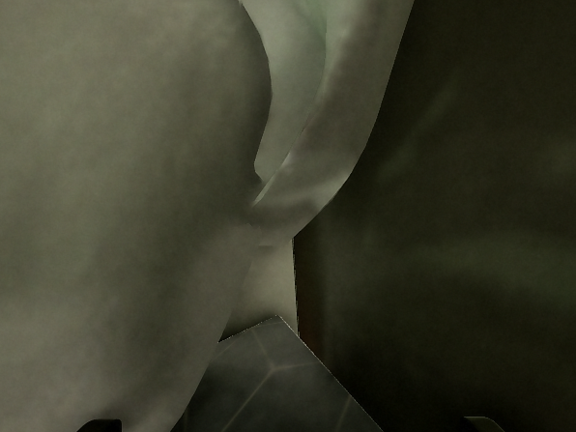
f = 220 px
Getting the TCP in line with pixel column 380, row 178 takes 3.5 centimetres to the right and 7.8 centimetres up.
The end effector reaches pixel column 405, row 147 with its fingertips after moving 4.0 centimetres to the right, 8.6 centimetres up and 0.9 centimetres forward.
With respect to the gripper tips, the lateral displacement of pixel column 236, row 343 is 3.3 centimetres to the left.
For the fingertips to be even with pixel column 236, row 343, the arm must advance 5.4 centimetres.
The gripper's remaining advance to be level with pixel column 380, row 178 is 2.1 centimetres.
